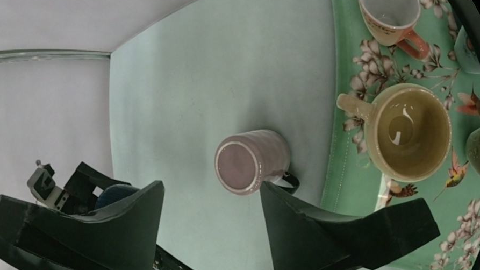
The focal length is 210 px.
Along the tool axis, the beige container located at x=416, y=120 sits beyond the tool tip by 54 mm.
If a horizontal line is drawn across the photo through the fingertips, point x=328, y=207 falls below it.
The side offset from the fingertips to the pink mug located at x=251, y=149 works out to 47 mm right.
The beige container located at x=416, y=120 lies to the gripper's right.
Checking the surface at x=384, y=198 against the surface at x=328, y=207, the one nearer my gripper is the surface at x=328, y=207.
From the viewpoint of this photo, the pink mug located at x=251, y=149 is 252 mm away.
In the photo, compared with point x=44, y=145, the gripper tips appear lower.
